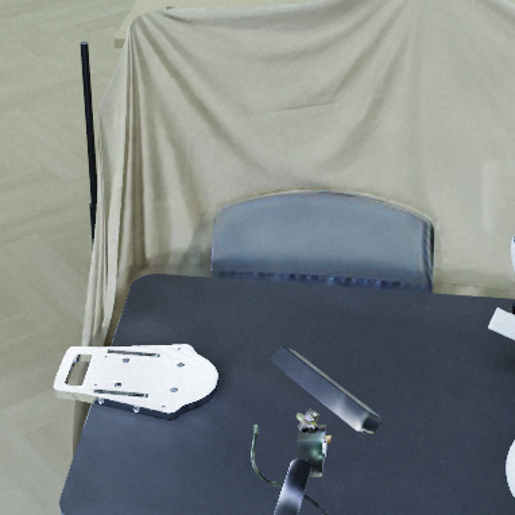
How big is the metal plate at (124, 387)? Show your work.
Real size ≈ 29.0 cm
Opposite edges: (54, 382), (218, 382)
Size in pixels = 218 − 54 = 164 px
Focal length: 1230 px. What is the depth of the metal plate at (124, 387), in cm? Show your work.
Distance = focal length × real size ÷ size in pixels = 1230 × 29.0 ÷ 164 = 217.5 cm
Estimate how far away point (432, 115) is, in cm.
246.4
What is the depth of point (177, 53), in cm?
228.6
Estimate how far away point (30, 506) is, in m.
2.950
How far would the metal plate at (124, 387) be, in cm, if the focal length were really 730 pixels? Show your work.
Distance = focal length × real size ÷ size in pixels = 730 × 29.0 ÷ 164 = 129.1 cm
